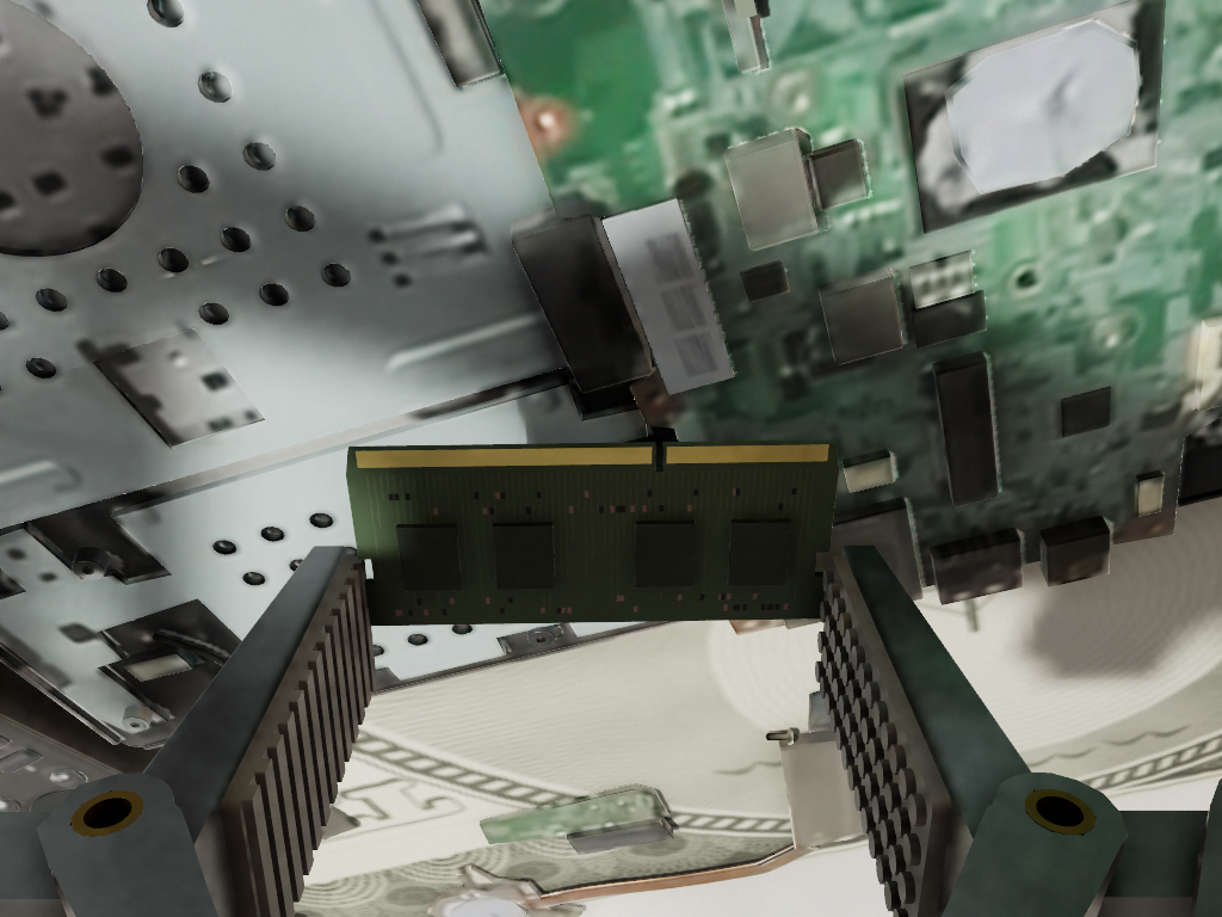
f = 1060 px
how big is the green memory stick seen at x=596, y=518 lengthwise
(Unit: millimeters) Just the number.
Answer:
67
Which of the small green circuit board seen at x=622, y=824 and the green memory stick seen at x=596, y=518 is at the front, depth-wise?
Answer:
green memory stick
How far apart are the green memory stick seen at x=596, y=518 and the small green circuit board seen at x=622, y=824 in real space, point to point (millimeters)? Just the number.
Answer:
199
